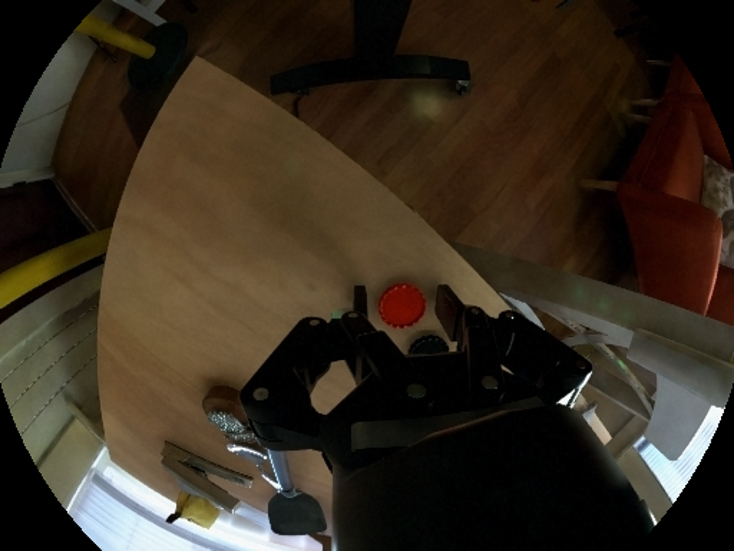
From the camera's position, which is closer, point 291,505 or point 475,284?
point 475,284

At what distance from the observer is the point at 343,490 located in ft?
0.146

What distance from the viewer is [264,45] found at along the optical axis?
2.092 ft

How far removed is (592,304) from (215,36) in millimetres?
1296

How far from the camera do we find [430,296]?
0.581ft

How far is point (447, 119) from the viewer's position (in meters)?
0.773

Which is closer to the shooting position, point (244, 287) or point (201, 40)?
point (244, 287)

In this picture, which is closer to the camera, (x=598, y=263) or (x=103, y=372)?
(x=103, y=372)

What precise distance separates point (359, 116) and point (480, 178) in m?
0.480

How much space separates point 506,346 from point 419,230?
8.6 cm

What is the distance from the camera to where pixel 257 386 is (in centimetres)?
7.7

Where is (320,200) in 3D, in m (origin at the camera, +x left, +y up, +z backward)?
(0.028, 0.045, -0.152)

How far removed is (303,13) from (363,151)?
2.029 feet

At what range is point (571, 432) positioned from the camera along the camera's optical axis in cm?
3.3

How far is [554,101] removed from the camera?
0.724m

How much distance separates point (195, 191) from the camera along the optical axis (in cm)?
14.5

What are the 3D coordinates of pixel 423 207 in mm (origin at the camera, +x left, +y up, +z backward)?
(-197, 237, -882)
